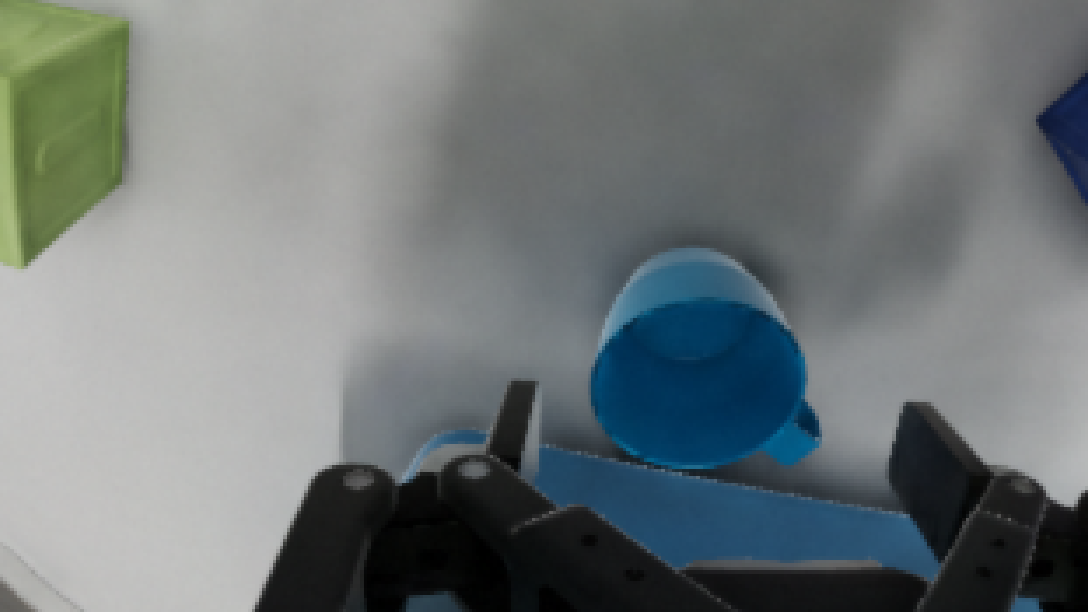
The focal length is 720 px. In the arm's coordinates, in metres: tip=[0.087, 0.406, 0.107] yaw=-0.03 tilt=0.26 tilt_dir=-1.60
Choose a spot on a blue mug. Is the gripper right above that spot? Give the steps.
Blue mug: pixel (729, 389)
Where the gripper would land: (701, 305)
Error right in the image ≈ 0.010 m
Error up in the image ≈ -0.021 m
Image right, in the arm's axes = (cos(yaw), sin(yaw)) = (cos(-0.03), sin(-0.03)) = (1.000, -0.030)
Image up, in the arm's axes = (-sin(yaw), cos(yaw)) = (0.030, 1.000)
Move = error right × image right + error up × image up = 0.010 × (1.000, -0.030) + (-0.021) × (0.030, 1.000) = (0.009, -0.021) m
New position = tip + move = (0.087, 0.406) + (0.009, -0.021) = (0.096, 0.385) m
Length of the move = √(0.009² + (-0.021)²) = 0.023 m
Lined up (within 0.02 m)? 0.023 ≥ 0.02, so no
